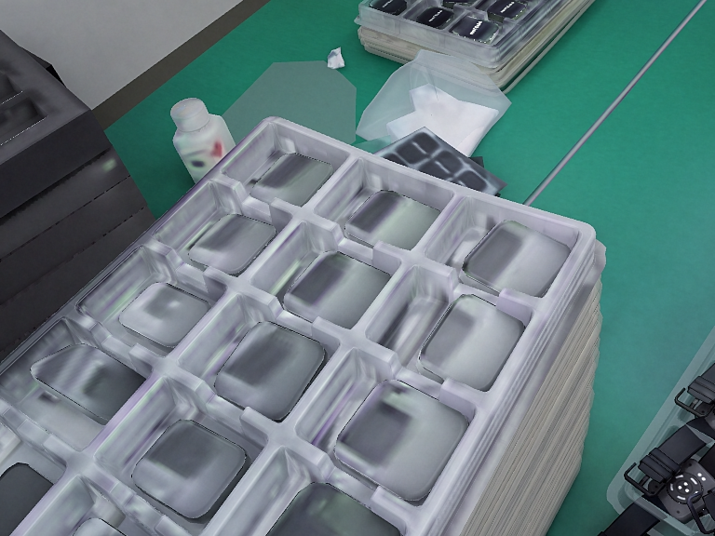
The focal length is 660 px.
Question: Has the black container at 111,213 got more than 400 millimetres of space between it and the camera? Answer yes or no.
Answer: Yes

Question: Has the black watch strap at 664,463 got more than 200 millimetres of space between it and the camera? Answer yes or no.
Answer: Yes

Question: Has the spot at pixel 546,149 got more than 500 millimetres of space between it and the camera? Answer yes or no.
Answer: Yes

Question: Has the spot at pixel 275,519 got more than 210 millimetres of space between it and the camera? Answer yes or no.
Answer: Yes

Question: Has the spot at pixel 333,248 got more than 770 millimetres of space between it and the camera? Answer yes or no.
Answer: No

